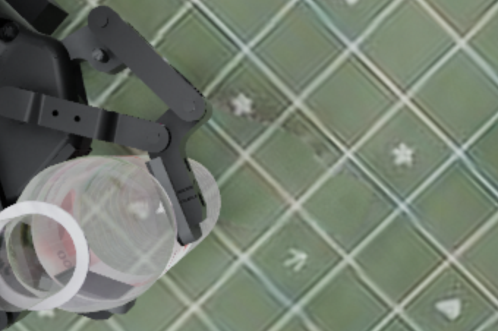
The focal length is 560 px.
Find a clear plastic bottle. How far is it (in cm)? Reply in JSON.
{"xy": [65, 243], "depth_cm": 16.0}
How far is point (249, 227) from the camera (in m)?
0.375
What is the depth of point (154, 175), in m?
0.224
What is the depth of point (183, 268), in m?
0.380
